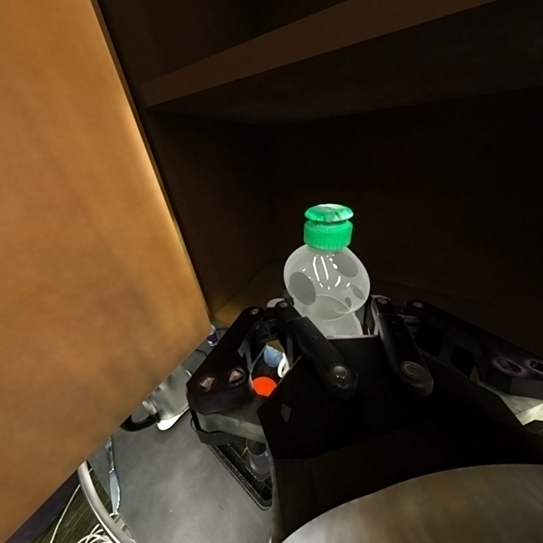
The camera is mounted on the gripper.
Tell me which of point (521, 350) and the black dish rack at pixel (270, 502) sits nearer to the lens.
Point (521, 350).
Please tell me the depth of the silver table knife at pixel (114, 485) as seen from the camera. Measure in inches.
23.5in.
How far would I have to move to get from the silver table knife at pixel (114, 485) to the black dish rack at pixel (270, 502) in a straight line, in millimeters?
478mm.
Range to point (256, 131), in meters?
0.368m.
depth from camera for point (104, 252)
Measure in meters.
0.204m.
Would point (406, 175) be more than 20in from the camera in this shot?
No.
